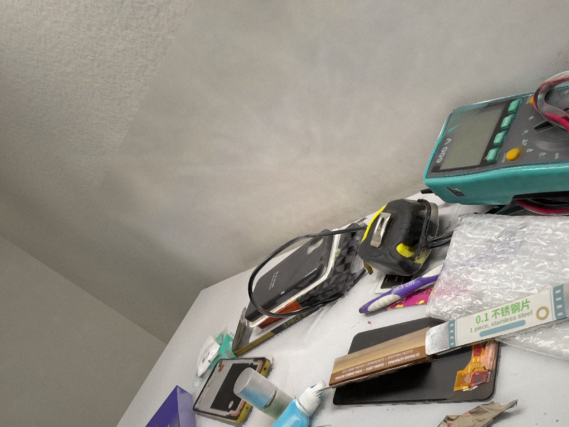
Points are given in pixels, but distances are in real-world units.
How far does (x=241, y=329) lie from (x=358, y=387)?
0.308 metres

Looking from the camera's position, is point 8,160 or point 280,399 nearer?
point 280,399

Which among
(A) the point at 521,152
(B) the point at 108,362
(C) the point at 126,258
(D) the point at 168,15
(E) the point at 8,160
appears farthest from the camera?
(B) the point at 108,362

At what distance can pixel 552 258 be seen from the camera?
0.285 m

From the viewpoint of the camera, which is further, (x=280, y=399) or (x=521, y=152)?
(x=280, y=399)

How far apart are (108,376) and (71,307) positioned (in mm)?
280

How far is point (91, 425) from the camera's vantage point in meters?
1.527

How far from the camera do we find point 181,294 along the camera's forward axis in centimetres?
120.5

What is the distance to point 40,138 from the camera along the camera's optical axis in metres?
0.858

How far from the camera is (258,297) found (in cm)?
59.9

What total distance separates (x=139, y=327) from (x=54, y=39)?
4.261 feet

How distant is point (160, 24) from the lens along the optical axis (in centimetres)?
51.2

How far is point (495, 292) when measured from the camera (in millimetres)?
307

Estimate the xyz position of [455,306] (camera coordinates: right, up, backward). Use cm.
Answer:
(12.4, -6.8, -32.7)

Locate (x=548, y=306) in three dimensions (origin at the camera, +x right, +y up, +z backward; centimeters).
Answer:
(15.7, -5.5, -26.8)

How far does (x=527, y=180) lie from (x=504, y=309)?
0.298 feet

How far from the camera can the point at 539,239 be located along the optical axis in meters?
0.298
